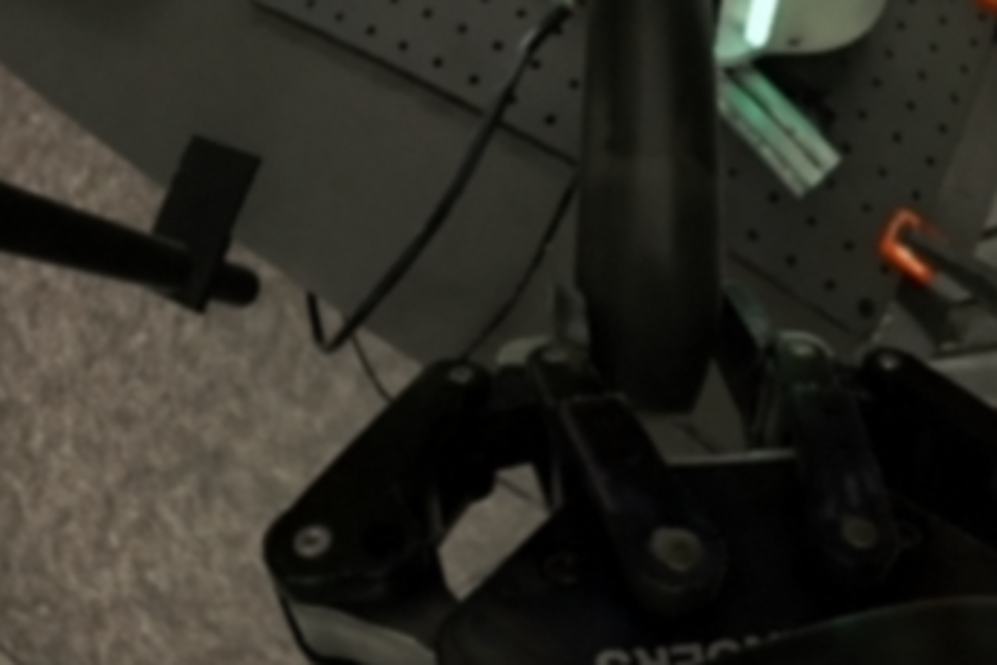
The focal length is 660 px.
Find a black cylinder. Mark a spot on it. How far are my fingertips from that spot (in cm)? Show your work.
Where the fingertips would meet: at (644, 314), depth ~ 17.5 cm
Black cylinder: at (674, 313), depth ~ 14.7 cm
Ahead = object depth - fingertip depth = 14.7 - 17.5 = -2.8 cm
Right of the fingertips ~ 0.3 cm
Down from the fingertips ~ 0.0 cm
Total distance = sqrt(ahead**2 + right**2 + down**2) = sqrt((-2.8)**2 + 0.3**2 + 0.0**2) = 2.8 cm
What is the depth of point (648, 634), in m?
0.072
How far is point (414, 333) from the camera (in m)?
0.362
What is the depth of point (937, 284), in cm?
34.0
